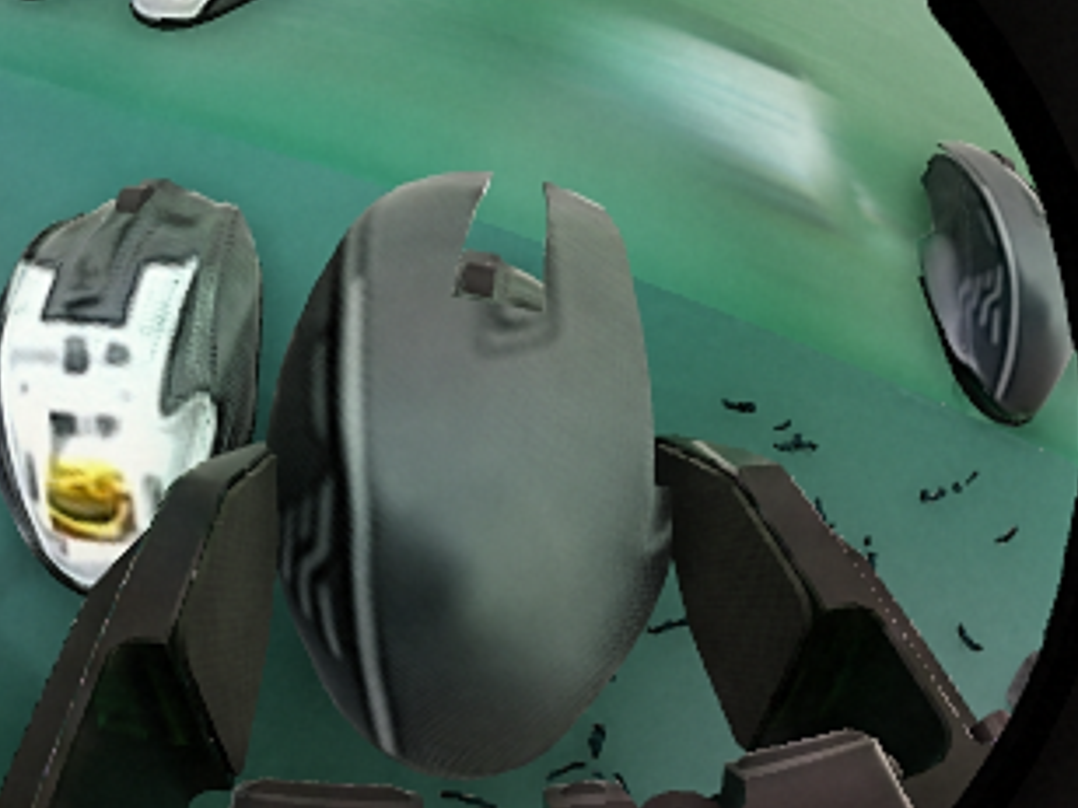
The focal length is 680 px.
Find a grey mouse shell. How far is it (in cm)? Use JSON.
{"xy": [449, 508], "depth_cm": 8.8}
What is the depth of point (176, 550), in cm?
6.4
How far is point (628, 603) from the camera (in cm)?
9.0
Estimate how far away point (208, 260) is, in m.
0.164
